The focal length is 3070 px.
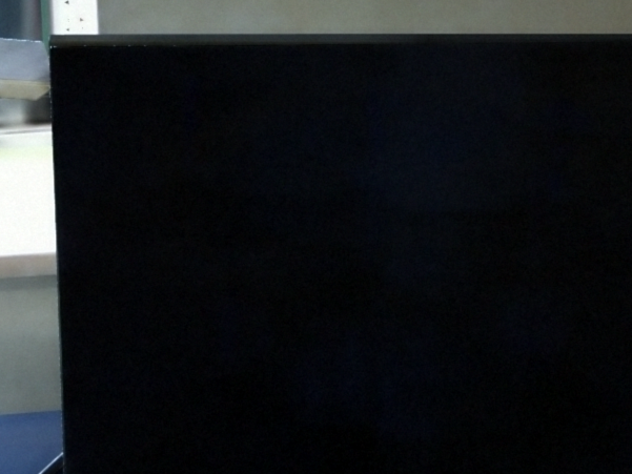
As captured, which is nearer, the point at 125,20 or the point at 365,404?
the point at 365,404

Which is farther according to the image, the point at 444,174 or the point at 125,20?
the point at 125,20

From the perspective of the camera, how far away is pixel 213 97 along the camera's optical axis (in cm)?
141.2

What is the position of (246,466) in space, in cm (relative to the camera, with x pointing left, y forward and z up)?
(3.4, 151.3, -11.3)

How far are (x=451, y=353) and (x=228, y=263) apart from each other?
12.0cm

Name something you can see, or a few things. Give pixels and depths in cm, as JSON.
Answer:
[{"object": "black cable", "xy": [59, 460], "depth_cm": 178.9}, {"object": "desk lamp", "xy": [23, 66], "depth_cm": 151.0}]

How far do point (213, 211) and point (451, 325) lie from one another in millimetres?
131

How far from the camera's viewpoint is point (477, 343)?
4.868ft

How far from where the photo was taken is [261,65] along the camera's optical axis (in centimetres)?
140.5

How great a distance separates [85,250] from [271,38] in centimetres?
13.9

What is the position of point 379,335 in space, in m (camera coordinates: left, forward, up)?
(-0.030, 1.479, -0.048)

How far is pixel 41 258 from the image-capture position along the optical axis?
74.60 inches

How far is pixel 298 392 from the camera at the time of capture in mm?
1493

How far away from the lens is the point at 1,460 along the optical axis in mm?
1799

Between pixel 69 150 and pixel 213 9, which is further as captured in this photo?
pixel 213 9

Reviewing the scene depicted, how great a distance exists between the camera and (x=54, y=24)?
1.930 m

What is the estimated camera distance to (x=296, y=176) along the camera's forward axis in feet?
4.705

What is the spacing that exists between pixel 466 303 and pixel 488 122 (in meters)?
0.098
